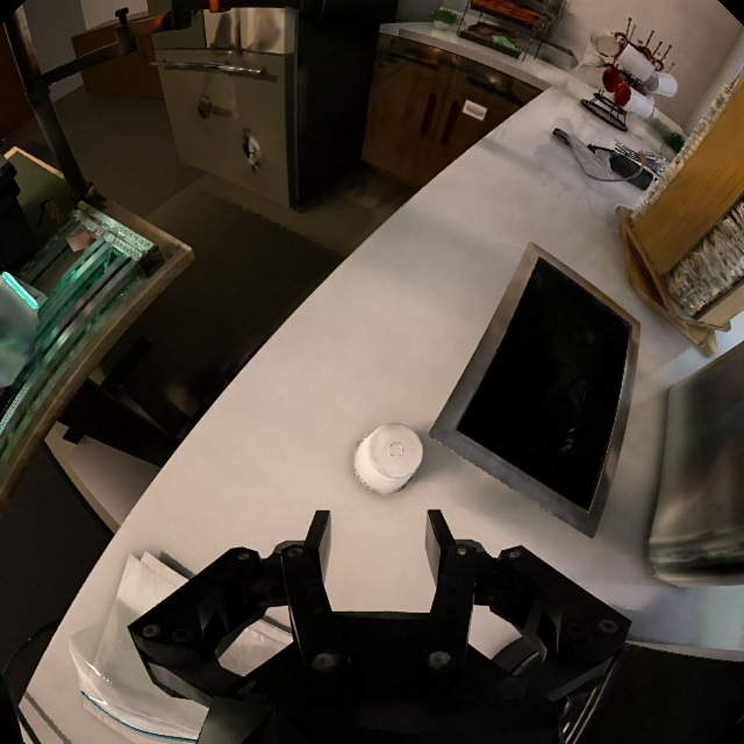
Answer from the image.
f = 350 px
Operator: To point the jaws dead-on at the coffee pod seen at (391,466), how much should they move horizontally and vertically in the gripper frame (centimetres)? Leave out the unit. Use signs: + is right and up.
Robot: +0.9, +1.4
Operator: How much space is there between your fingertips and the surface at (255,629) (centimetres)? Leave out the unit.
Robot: 13.7
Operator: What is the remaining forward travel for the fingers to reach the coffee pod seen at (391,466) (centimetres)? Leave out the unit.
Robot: 5.3
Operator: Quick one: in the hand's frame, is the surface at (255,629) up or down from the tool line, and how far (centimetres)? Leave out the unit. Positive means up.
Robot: -10.6
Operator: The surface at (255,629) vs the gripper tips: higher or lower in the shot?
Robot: lower
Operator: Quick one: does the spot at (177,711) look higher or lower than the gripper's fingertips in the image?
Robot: lower
